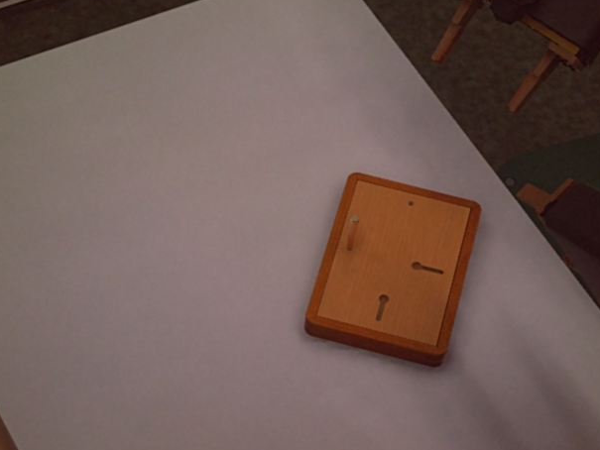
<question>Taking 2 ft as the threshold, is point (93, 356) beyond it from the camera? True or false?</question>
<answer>True.</answer>
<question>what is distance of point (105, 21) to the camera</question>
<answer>That's 8.5 ft.</answer>
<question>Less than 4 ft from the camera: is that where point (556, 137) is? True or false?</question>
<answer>False.</answer>
